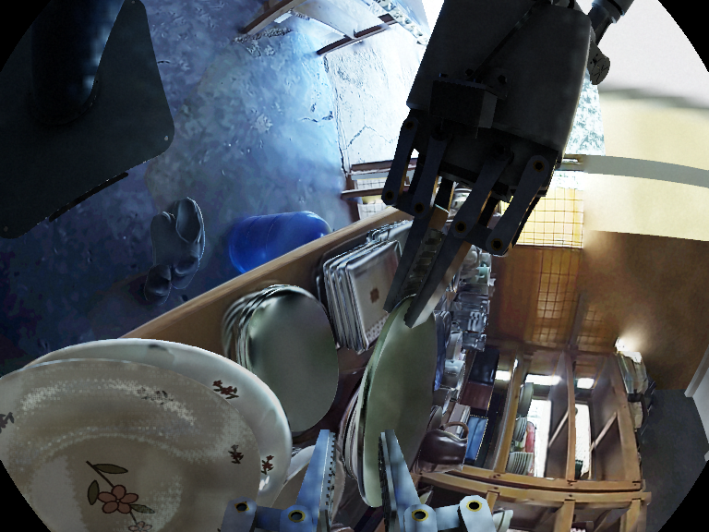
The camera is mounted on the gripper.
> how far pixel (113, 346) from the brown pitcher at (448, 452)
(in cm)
60.0
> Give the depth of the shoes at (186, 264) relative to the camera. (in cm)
81.4
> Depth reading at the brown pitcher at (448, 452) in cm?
46.5
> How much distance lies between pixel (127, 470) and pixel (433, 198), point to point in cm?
22.0
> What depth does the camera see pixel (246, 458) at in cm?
13.5
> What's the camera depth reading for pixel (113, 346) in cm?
7.3
